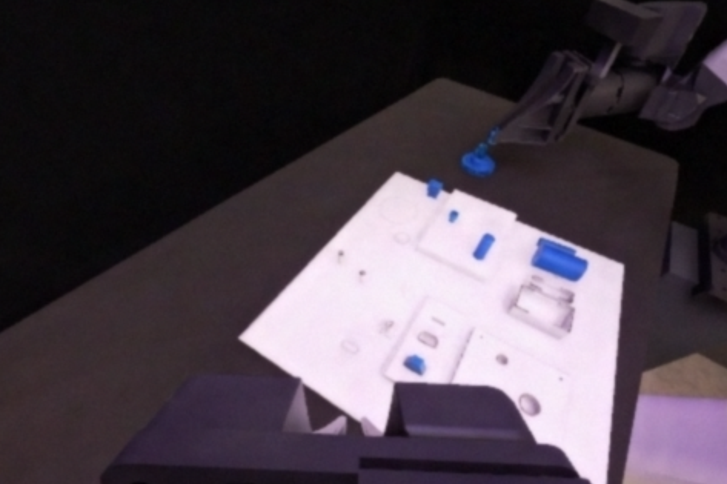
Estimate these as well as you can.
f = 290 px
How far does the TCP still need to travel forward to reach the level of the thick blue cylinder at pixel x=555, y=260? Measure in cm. 25.8
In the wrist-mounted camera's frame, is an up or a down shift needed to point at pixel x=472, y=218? up
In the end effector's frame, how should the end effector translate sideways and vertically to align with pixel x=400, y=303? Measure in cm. right 4.7 / down 4.6
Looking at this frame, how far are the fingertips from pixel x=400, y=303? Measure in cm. 22.4
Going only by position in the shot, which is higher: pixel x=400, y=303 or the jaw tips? pixel x=400, y=303
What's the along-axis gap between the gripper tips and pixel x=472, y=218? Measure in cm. 33.9
